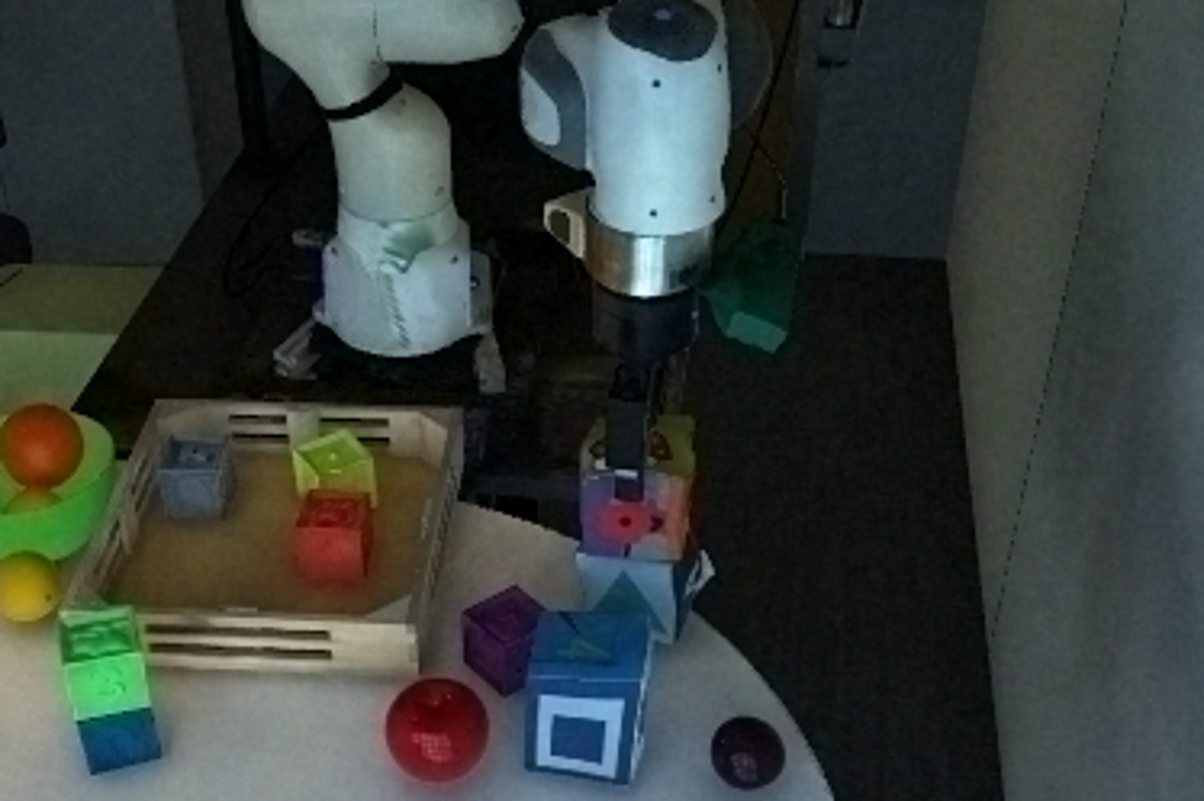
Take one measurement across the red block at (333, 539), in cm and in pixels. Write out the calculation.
Actual size ≈ 7.5 cm
Edge pixels: (333, 488), (333, 578)
Apparent size = 578 - 488 = 90 px
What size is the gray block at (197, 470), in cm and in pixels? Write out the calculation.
Actual size ≈ 7.5 cm
Edge pixels: (197, 435), (197, 520)
Apparent size = 520 - 435 = 85 px
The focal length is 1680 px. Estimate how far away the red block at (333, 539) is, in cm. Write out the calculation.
Distance = focal length * actual size / apparent size = 1680 * 7.5 / 90 = 140.0 cm
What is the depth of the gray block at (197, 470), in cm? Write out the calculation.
Distance = focal length * actual size / apparent size = 1680 * 7.5 / 85 = 148.2 cm
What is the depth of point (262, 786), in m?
1.22
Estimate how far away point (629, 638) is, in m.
1.20
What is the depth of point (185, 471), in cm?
143.0
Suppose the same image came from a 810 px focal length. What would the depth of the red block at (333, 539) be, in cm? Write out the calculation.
Distance = focal length * actual size / apparent size = 810 * 7.5 / 90 = 67.5 cm
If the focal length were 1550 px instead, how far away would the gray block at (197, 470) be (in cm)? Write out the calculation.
Distance = focal length * actual size / apparent size = 1550 * 7.5 / 85 = 136.8 cm
